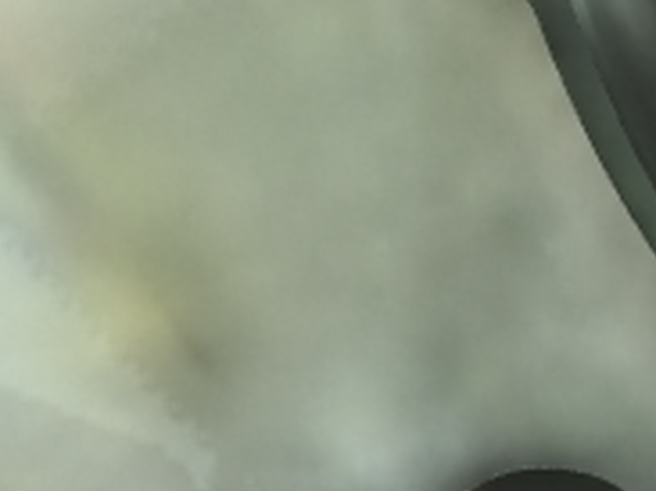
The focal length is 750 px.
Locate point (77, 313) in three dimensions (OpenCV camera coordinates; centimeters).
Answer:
(-4.6, 1.4, 16.6)

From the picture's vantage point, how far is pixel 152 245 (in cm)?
15.9

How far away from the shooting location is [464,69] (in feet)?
0.461

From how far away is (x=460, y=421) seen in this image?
0.521 ft

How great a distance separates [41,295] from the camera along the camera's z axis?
166 millimetres

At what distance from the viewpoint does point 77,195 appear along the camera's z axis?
0.159 m

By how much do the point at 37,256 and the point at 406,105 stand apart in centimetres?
7.7

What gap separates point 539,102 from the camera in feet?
0.458

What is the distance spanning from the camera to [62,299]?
0.165 metres

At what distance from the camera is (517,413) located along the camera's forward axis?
0.156 m

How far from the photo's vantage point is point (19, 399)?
0.566 ft

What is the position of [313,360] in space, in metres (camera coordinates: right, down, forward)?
(-0.002, 0.024, 0.160)

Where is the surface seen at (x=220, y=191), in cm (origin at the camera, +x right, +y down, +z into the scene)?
(-1.8, -1.0, 15.4)
